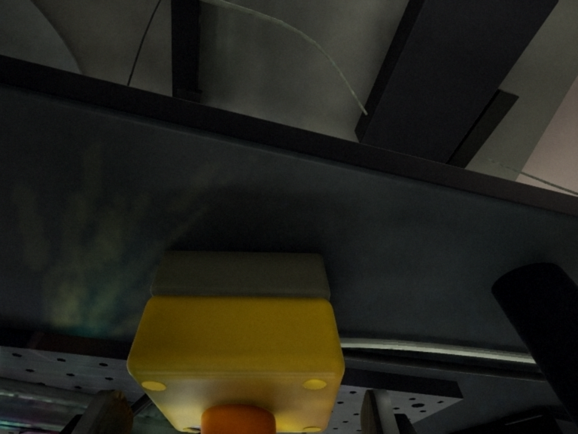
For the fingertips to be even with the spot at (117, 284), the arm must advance 4 cm.
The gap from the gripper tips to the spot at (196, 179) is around 8 cm.
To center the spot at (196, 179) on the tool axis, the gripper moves 2 cm left and 7 cm up.
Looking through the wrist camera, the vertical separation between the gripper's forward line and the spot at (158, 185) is 7 cm up.
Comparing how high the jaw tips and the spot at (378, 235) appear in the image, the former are lower.
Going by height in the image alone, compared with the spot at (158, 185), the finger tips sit lower.
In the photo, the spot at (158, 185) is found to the left of the gripper.
